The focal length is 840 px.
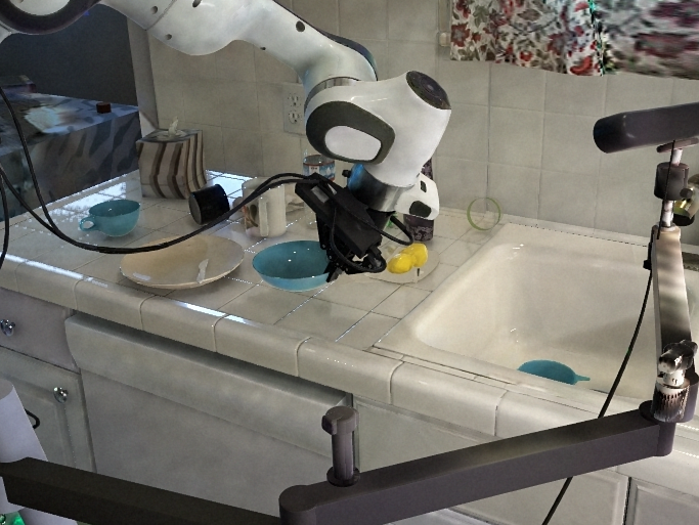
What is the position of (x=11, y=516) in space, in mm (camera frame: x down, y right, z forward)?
(302, -402, 996)

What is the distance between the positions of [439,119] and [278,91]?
891 mm

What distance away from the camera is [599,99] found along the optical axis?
1507 millimetres

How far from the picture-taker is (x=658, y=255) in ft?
2.327

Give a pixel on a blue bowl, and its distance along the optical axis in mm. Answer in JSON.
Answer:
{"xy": [284, 263], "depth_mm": 1357}

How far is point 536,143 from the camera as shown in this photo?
1.598 m

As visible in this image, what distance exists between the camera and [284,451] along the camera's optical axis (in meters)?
1.343

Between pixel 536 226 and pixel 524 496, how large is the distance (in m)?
0.664

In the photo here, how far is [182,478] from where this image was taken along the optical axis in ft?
4.947

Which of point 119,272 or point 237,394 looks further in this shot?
point 119,272

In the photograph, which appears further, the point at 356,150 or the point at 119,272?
the point at 119,272

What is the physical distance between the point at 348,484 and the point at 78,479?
0.608 ft

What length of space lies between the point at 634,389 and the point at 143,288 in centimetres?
87.2

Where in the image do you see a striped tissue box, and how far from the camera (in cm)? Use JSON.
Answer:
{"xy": [172, 157], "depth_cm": 182.0}

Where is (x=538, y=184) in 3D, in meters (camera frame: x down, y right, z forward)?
(-0.151, 0.366, 1.627)

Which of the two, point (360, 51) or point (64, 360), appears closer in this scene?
point (360, 51)

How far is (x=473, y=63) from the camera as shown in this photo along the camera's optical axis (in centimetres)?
160.3

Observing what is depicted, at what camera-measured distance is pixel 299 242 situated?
1370 mm

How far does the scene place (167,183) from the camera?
1848mm
